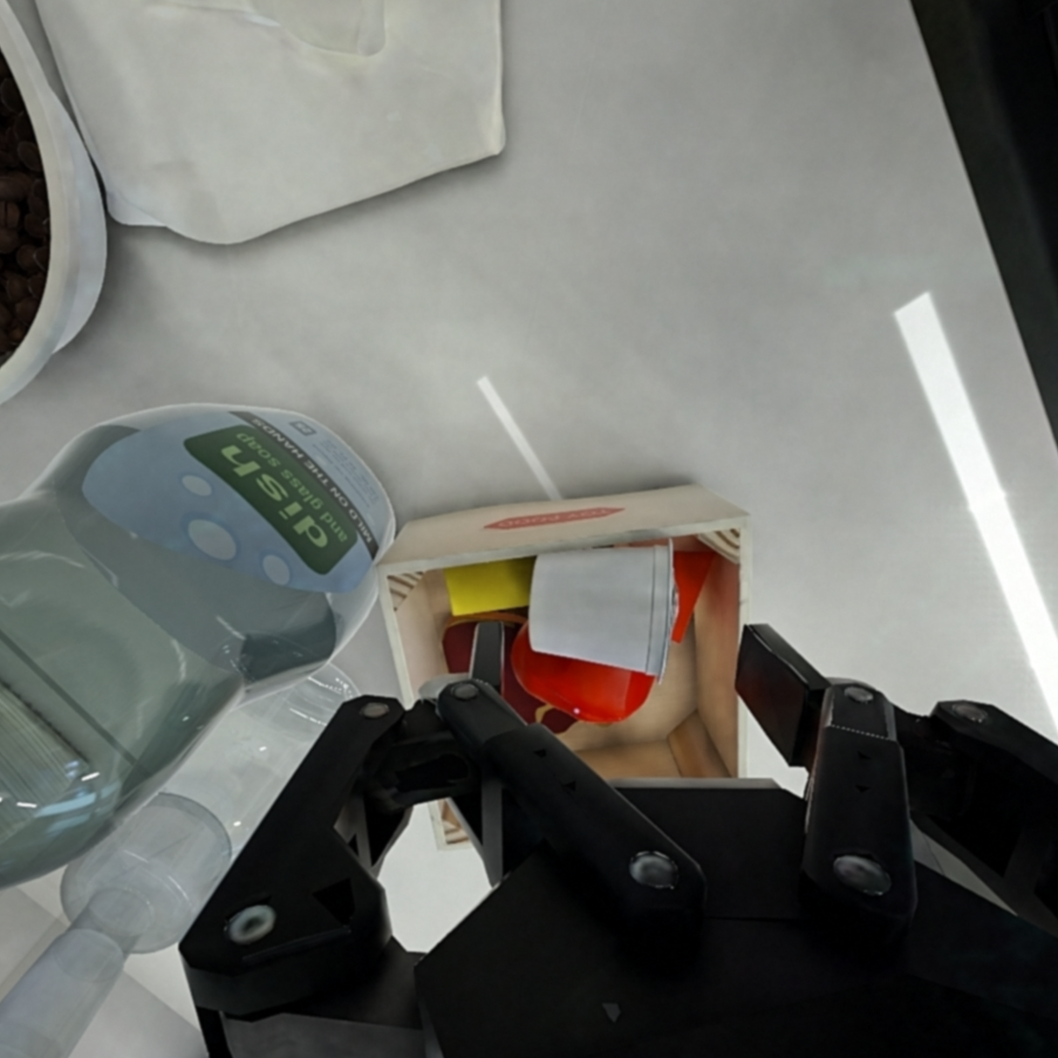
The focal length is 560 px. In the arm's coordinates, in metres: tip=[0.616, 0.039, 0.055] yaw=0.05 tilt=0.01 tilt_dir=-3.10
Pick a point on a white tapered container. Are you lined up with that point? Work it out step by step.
White tapered container: pixel (626, 614)
Spot straight below the gripper: (609, 629)
Error right in the image: about 0.005 m
Error up in the image: about 0.005 m
Image right, in the arm's axes = (cos(yaw), sin(yaw)) = (cos(0.05), sin(0.05)) = (0.999, 0.050)
Image up, in the arm's axes = (-sin(yaw), cos(yaw)) = (-0.050, 0.999)
Move = error right * image right + error up * image up = 0.005 * (0.999, 0.050) + 0.005 * (-0.050, 0.999) = (0.005, 0.005) m
Goal = tip + move = (0.616, 0.039) + (0.005, 0.005) = (0.621, 0.044) m
Distance to move = sqrt(0.005^2 + 0.005^2) = 0.007 m
Lined up (within 0.02 m)? 0.007 < 0.02, so yes
